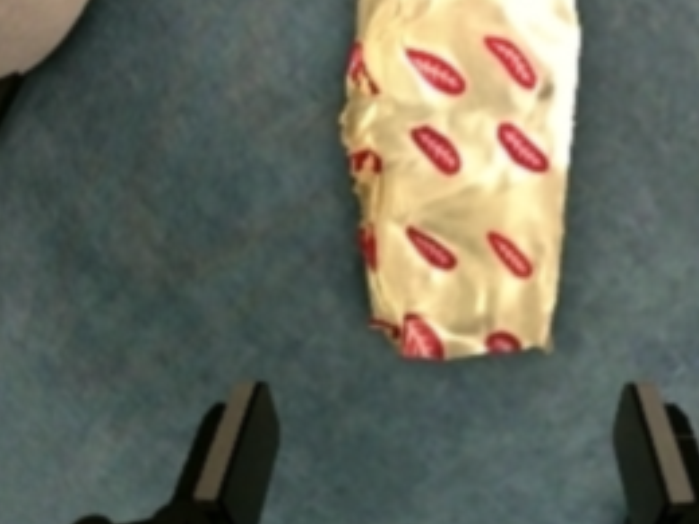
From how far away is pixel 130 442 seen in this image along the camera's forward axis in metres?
0.312

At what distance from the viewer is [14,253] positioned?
29.0 cm

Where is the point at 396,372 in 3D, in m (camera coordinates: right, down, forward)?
(0.020, 0.049, 0.264)

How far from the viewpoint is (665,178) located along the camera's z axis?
21.5cm

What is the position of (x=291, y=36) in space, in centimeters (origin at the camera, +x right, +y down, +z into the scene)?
(-2.5, -9.0, 22.9)

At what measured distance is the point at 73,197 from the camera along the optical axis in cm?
27.2

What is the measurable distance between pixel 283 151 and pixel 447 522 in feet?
0.652

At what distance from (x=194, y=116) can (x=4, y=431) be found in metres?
0.246

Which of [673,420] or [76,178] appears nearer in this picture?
[673,420]

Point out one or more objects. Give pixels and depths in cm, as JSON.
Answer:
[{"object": "snack package", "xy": [487, 232], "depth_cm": 21.1}]

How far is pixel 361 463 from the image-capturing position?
0.932 feet

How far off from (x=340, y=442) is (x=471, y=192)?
0.143 m

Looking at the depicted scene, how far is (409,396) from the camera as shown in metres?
0.267

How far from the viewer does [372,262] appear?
0.233 meters

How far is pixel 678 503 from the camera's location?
0.095m

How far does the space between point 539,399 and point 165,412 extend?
18.8 cm

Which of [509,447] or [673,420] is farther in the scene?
[509,447]

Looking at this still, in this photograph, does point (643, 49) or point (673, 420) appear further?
point (643, 49)
